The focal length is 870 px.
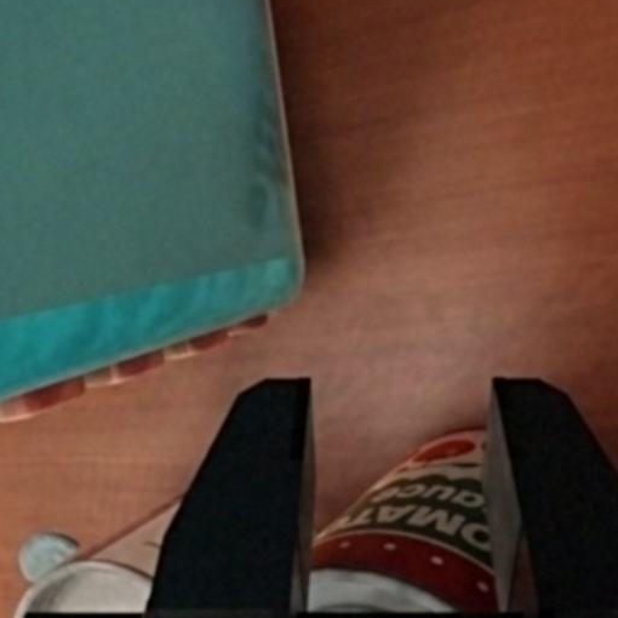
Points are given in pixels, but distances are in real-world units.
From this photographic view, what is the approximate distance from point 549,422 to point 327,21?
0.124 m

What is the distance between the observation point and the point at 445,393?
21.2cm

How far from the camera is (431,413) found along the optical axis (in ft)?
0.704

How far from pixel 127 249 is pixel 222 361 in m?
0.104

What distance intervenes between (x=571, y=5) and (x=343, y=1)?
5.3cm

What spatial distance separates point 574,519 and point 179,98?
3.77 inches

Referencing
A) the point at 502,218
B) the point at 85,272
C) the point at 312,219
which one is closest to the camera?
the point at 85,272

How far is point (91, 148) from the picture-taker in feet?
0.438

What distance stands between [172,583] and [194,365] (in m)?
0.142

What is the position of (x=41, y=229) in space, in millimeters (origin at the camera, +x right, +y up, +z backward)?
(-37, 11, -123)

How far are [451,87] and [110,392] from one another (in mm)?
132

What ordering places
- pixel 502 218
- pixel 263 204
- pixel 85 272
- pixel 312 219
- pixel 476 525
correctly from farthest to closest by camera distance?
pixel 312 219 > pixel 502 218 > pixel 263 204 > pixel 476 525 > pixel 85 272

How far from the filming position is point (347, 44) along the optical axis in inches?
8.25

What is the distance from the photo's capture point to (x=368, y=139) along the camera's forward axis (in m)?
0.211

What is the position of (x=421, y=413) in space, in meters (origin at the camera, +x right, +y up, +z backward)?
(0.028, -0.026, -0.216)

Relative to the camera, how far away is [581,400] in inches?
7.76

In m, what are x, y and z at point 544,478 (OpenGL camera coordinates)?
(0.032, -0.023, -0.116)

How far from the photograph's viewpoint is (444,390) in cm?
21.2

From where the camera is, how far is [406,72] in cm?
20.4

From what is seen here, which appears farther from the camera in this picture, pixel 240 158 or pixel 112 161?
pixel 240 158

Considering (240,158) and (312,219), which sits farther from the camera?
(312,219)

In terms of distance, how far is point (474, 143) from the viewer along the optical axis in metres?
0.199
